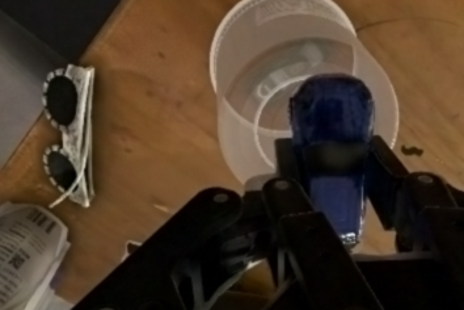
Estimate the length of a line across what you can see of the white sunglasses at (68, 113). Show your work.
True size ≈ 10.1 cm
Opposite edges: (68, 64), (68, 195)
Apparent size = 195 - 64 = 131 px
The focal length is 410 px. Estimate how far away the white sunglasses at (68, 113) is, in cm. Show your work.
Distance = focal length × true size / apparent size = 410 × 10.1 / 131 = 31.6 cm
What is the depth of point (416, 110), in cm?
33.7
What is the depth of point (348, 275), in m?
0.079
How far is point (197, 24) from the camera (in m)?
0.305
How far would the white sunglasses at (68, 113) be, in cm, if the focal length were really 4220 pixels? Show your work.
Distance = focal length × true size / apparent size = 4220 × 10.1 / 131 = 325.4 cm
